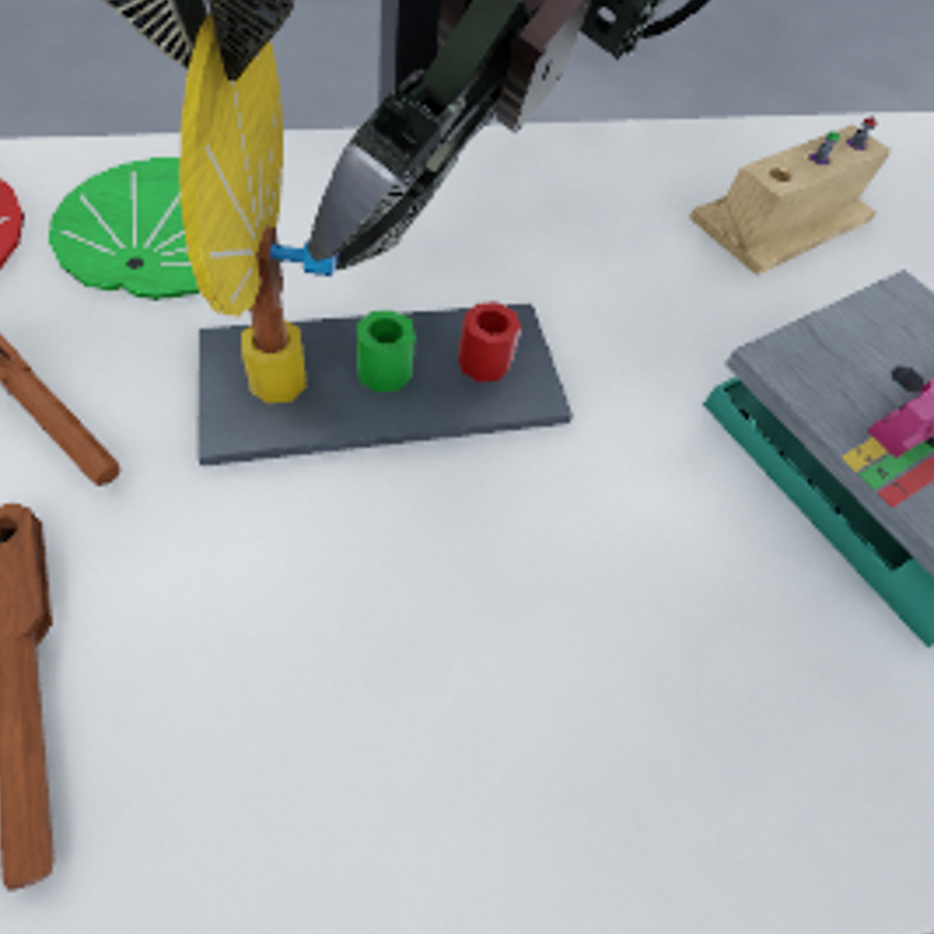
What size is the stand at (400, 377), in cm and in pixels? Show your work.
Physical size ≈ 21.7 cm
Opposite edges: (199, 397), (552, 362)
Size in pixels = √((552 − 199)² + (397 − 362)²) = 355 px
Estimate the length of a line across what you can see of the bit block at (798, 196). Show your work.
Physical size ≈ 15.8 cm
Opposite edges: (713, 239), (891, 150)
Size in pixels = √((891 − 713)² + (239 − 150)²) = 199 px
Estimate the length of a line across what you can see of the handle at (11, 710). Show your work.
Physical size ≈ 16.6 cm
Opposite edges: (8, 504), (14, 891)
Size in pixels = √((14 − 8)² + (891 − 504)²) = 387 px
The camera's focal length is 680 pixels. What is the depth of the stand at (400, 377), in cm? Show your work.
Depth = focal length × physical size / size in pixels = 680 × 21.7 / 355 = 41.6 cm
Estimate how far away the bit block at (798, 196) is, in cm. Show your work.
Depth = focal length × physical size / size in pixels = 680 × 15.8 / 199 = 54.0 cm
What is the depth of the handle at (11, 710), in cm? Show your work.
Depth = focal length × physical size / size in pixels = 680 × 16.6 / 387 = 29.2 cm
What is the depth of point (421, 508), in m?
0.383
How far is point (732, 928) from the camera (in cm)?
28.5
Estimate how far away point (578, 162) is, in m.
0.594
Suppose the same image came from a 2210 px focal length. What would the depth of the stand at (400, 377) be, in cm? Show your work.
Depth = focal length × physical size / size in pixels = 2210 × 21.7 / 355 = 135.1 cm
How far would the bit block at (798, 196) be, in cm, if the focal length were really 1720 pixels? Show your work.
Depth = focal length × physical size / size in pixels = 1720 × 15.8 / 199 = 136.6 cm
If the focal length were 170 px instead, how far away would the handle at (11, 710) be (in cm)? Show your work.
Depth = focal length × physical size / size in pixels = 170 × 16.6 / 387 = 7.3 cm
